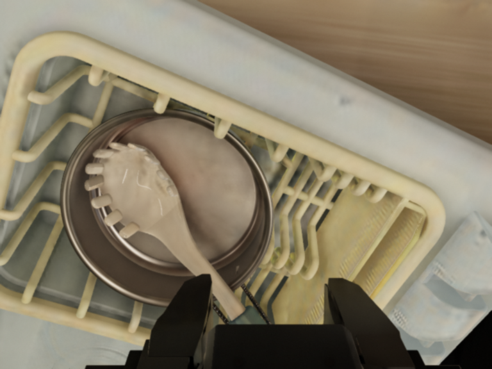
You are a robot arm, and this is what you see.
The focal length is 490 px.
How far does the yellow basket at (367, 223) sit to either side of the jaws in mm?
Right 49 millimetres

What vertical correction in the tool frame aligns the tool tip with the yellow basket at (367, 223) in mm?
Up 3 millimetres

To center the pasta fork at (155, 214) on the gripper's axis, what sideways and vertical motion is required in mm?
Left 52 millimetres and up 1 millimetre

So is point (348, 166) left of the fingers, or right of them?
Right

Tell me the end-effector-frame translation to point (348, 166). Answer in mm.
Right 34 millimetres, up 37 millimetres and forward 43 millimetres

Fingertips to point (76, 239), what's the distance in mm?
110 millimetres

